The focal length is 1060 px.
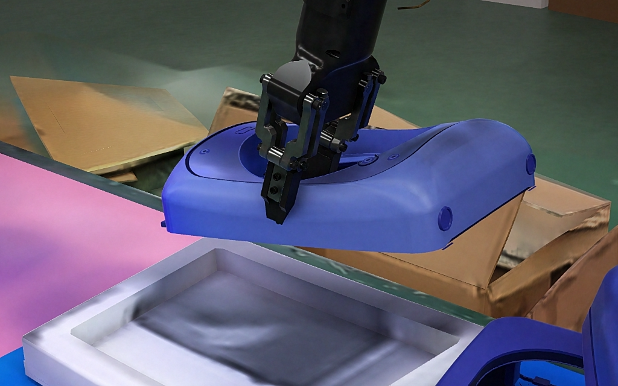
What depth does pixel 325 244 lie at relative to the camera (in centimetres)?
68.1

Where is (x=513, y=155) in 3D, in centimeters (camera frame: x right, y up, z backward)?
(14.0, 2.5, -73.0)

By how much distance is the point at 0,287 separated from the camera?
107.4 cm

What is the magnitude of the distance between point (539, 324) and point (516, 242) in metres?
1.225

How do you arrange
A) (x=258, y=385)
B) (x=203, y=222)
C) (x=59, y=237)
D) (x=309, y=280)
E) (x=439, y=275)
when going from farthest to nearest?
1. (x=439, y=275)
2. (x=59, y=237)
3. (x=309, y=280)
4. (x=258, y=385)
5. (x=203, y=222)

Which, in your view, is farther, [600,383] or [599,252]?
[599,252]

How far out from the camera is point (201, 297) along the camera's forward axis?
1.006 m

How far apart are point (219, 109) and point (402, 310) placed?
1.112m

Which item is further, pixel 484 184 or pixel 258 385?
pixel 258 385

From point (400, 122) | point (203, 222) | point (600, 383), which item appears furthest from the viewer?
point (400, 122)

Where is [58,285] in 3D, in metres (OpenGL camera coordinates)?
(-0.253, -0.094, -1.074)

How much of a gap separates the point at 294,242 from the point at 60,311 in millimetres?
410

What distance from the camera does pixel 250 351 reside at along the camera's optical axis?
2.989ft

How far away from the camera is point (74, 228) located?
3.949 feet

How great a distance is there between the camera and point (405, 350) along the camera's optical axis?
90.8cm

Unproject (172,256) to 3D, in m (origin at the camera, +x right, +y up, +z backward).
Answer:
(-0.133, -0.062, -1.034)

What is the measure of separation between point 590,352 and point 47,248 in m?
0.673

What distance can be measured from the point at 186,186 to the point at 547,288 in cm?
108.5

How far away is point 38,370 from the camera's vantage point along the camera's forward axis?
891mm

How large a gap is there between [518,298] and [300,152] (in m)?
1.052

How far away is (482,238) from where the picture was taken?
5.105 ft

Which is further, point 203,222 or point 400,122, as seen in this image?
point 400,122

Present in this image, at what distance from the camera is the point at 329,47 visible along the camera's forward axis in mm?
633
